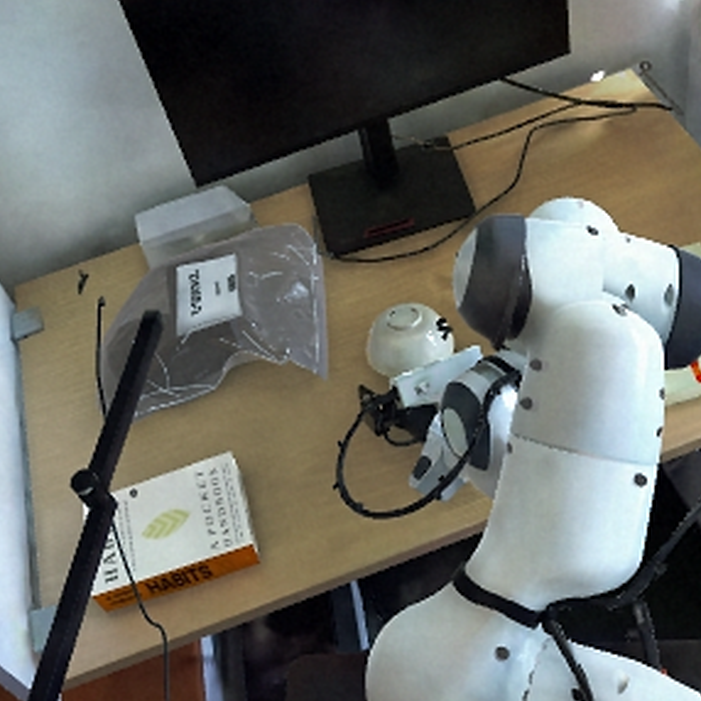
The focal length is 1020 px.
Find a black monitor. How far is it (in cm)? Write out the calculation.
Pixel: (442, 1)
Edge pixels: (177, 139), (568, 5)
Apparent span = sqrt((568 - 177)^2 + (139 - 5)^2) = 413 px
Physical span ≈ 61.2 cm
Distance from the camera = focal length * physical span / apparent span = 1020 * 61.2 / 413 = 151.1 cm
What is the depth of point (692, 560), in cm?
204.9
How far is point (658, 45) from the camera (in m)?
1.904
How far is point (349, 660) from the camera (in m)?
1.170
